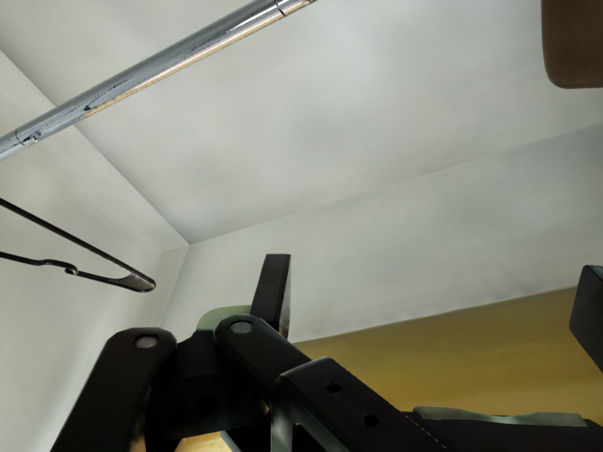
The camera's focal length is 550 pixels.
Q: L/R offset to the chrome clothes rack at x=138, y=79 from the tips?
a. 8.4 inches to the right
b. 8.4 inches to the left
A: b
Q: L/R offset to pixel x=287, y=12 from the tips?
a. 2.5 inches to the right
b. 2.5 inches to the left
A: b
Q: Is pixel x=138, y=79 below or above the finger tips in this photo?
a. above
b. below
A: a
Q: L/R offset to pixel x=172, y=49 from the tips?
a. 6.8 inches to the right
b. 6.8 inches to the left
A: b
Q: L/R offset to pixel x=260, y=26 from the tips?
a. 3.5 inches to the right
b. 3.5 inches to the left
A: b
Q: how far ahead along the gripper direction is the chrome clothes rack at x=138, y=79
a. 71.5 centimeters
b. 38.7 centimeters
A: b
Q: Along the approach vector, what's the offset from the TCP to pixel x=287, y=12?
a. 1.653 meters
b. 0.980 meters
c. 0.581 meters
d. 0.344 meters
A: d
